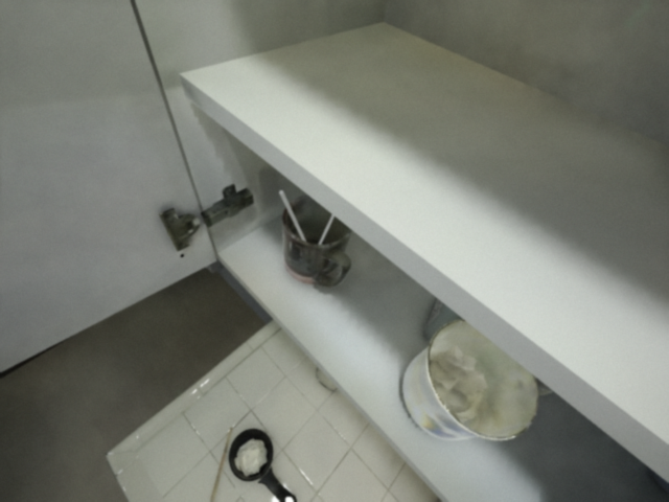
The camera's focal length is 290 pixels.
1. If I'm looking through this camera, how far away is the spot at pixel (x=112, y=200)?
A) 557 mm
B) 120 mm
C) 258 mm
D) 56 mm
C)
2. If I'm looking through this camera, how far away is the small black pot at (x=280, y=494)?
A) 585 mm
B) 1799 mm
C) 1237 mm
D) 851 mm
A)
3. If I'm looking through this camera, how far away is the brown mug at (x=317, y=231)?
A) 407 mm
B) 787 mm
A)
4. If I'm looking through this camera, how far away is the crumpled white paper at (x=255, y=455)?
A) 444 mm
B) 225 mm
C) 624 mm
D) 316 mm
C)
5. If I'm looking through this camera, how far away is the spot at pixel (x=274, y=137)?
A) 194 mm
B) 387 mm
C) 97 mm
A)
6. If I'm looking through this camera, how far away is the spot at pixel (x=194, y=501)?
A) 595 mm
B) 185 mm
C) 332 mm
A)
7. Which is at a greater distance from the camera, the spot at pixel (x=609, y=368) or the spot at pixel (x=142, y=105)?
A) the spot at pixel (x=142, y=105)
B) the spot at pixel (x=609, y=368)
A)
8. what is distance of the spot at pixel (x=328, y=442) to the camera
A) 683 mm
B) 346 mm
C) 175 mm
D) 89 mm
A)
